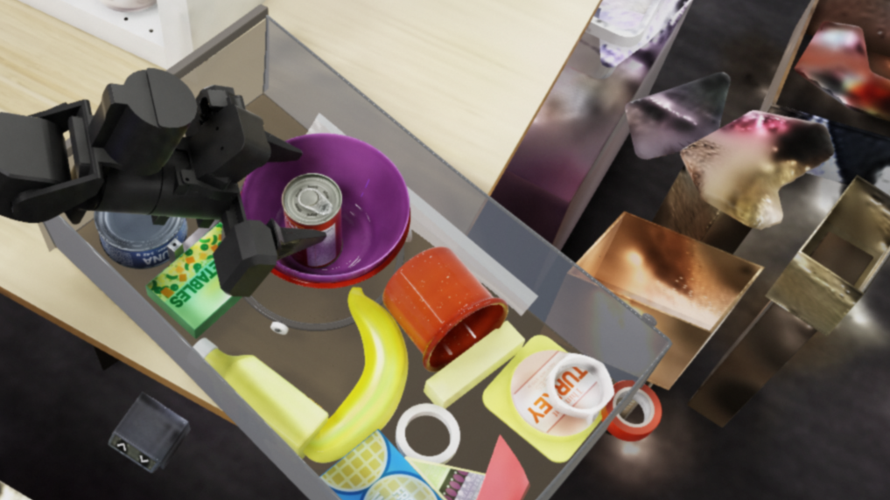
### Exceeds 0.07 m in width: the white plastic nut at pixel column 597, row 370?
No.

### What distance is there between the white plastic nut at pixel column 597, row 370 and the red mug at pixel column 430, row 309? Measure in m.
0.166 m.

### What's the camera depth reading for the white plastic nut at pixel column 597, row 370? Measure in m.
0.947 m.

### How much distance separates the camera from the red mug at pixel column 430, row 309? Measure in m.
0.915 m.

